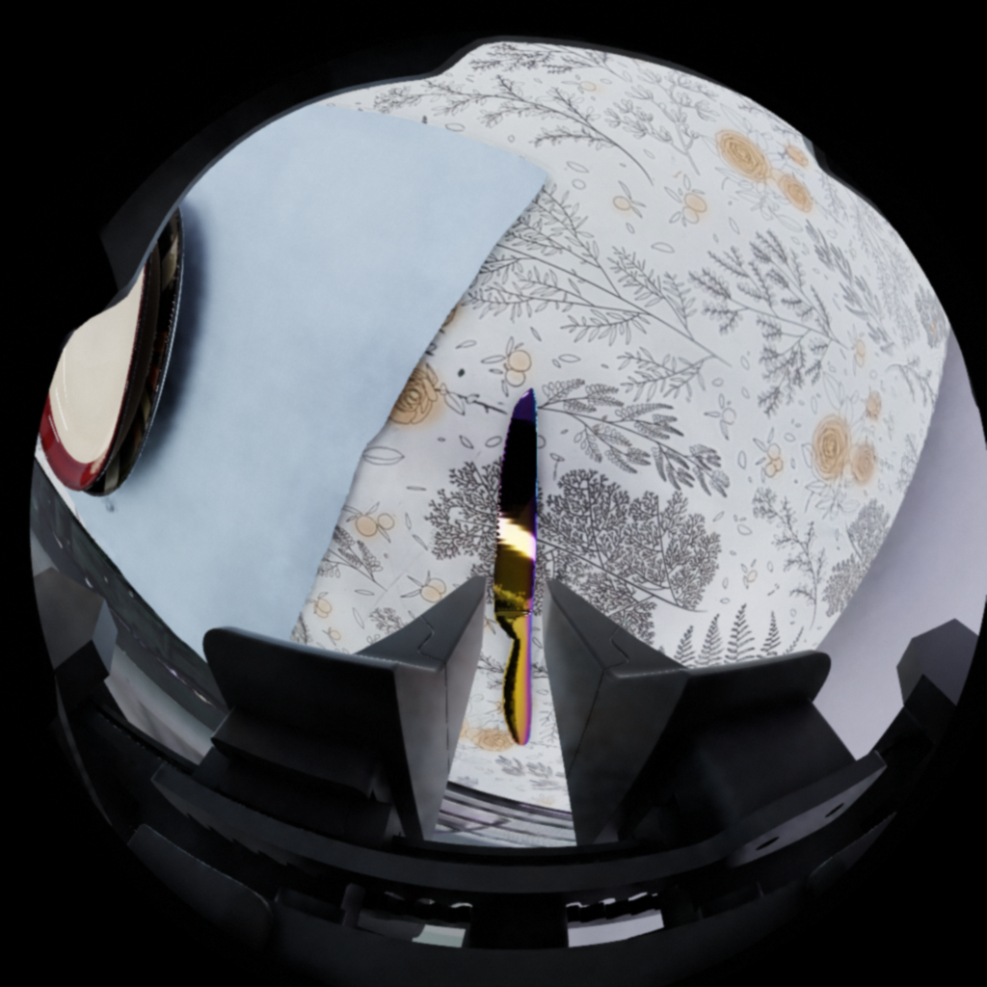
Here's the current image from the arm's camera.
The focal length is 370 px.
For a straight-on approach to the spot at [206, 268], shift the end effector 177 mm left and 148 mm up.
The fingertips lie closer to one of the shiny gold purple utensil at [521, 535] and the spot at [671, 614]: the shiny gold purple utensil.
Depth aside, aligning with the spot at [345, 174] needs a move of 85 mm left and 182 mm up.
